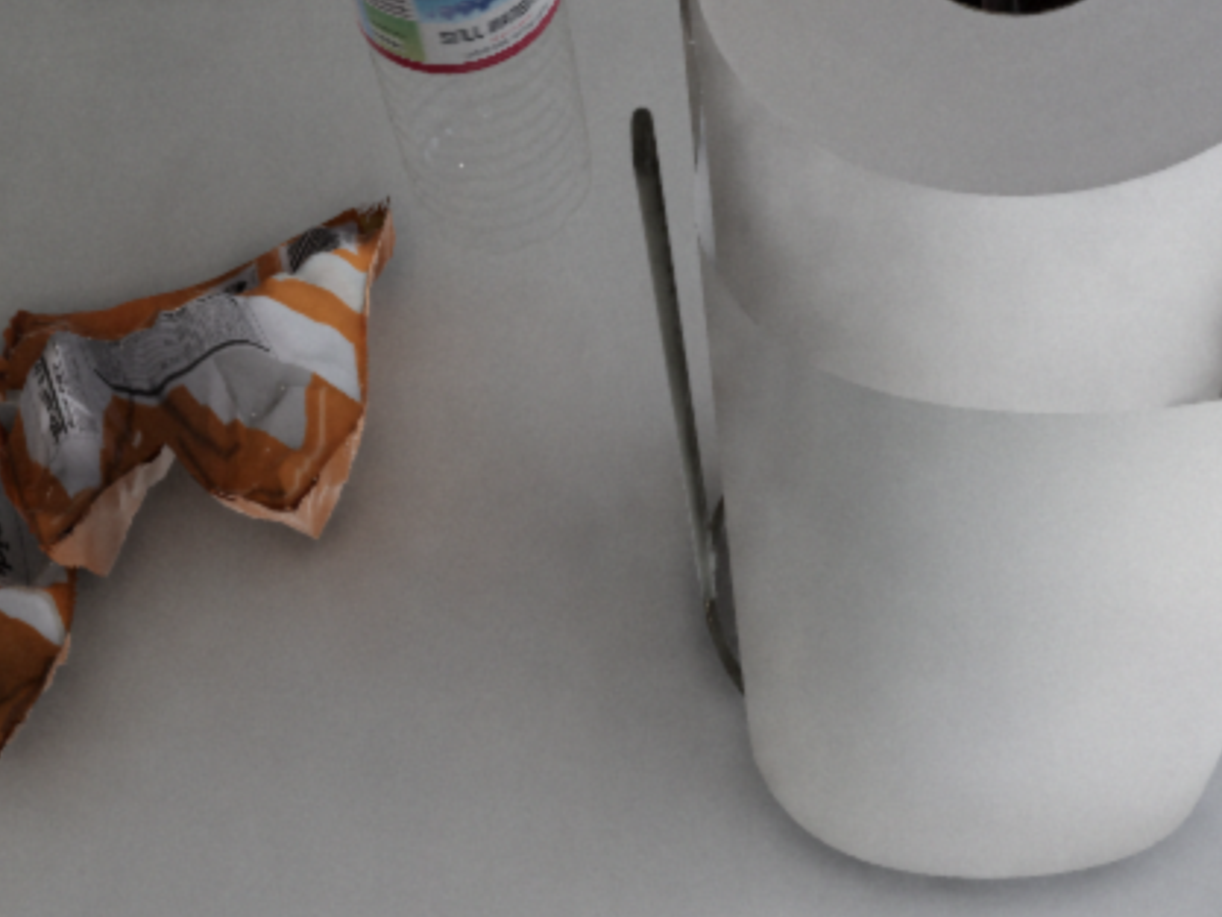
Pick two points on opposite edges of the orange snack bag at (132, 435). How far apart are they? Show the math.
Physical size ≈ 11.9 cm
Edge pixels: (0, 477), (369, 361)
Size in the image = √((369 − 0)² + (477 − 361)²) = 387 px
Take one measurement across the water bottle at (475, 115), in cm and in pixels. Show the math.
Physical size ≈ 6.1 cm
Edge pixels: (392, 130), (582, 98)
Size in the image = √((582 − 392)² + (130 − 98)²) = 193 px
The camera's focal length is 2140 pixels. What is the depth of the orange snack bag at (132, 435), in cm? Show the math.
Distance = focal length × physical size ÷ size in the image = 2140 × 11.9 ÷ 387 = 65.8 cm
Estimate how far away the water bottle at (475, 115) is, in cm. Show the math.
Distance = focal length × physical size ÷ size in the image = 2140 × 6.1 ÷ 193 = 67.6 cm
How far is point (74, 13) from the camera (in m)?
0.786
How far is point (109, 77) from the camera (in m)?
0.773
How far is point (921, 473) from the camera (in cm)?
38.7
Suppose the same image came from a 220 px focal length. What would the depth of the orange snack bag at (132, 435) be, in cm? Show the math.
Distance = focal length × physical size ÷ size in the image = 220 × 11.9 ÷ 387 = 6.8 cm
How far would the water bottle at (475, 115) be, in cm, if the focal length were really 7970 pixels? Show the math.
Distance = focal length × physical size ÷ size in the image = 7970 × 6.1 ÷ 193 = 251.9 cm
